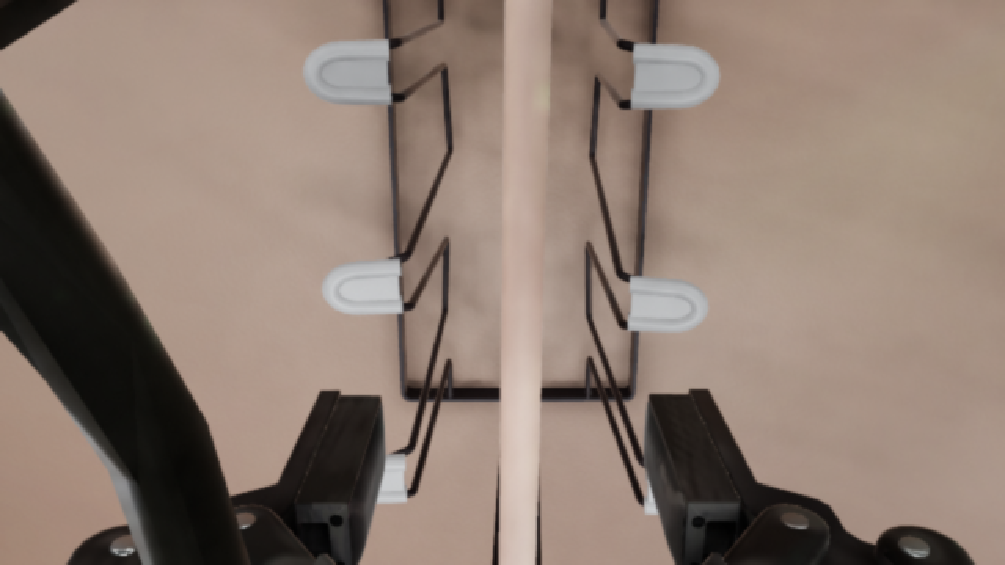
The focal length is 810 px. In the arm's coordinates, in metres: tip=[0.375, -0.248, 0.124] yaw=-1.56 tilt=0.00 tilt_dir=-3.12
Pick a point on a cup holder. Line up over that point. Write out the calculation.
Cup holder: pixel (523, 76)
Going straight down, the gripper lands at: (511, 332)
Offset right in the picture ≈ 0.003 m
Offset up in the picture ≈ 0.080 m
Picture right, in the arm's axes = (cos(yaw), sin(yaw)) = (cos(-1.56), sin(-1.56)) = (0.011, -1.000)
Picture up, in the arm's axes = (-sin(yaw), cos(yaw)) = (1.000, 0.011)
Move = offset right × picture right + offset up × picture up = 0.003 × (0.011, -1.000) + 0.080 × (1.000, 0.011) = (0.080, -0.002) m
Target = tip + move = (0.375, -0.248) + (0.080, -0.002) = (0.455, -0.250) m
Distance to move = √(0.080² + (-0.002)²) = 0.080 m
Lined up before the move (within 0.02 m)? 0.080 ≥ 0.02, so no
